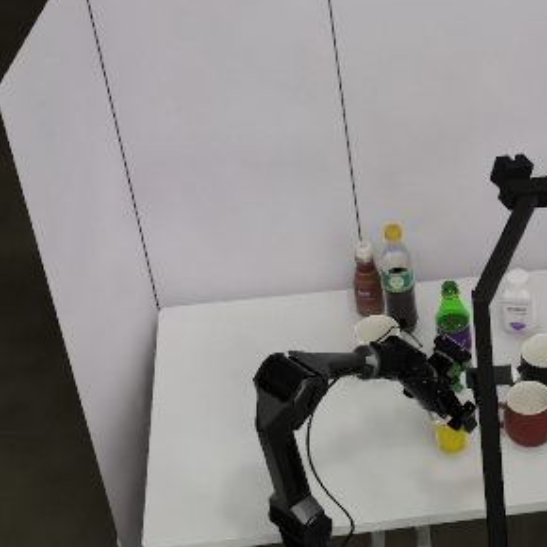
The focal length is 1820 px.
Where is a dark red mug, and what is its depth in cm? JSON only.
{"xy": [532, 408], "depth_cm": 320.6}
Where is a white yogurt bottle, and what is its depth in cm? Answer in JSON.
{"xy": [523, 300], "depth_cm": 331.6}
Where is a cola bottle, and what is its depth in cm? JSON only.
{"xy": [400, 298], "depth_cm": 334.5}
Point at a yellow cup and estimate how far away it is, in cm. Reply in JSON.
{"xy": [446, 442], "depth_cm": 315.3}
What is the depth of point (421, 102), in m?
3.255
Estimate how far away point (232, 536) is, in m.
3.086
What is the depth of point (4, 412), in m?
4.521
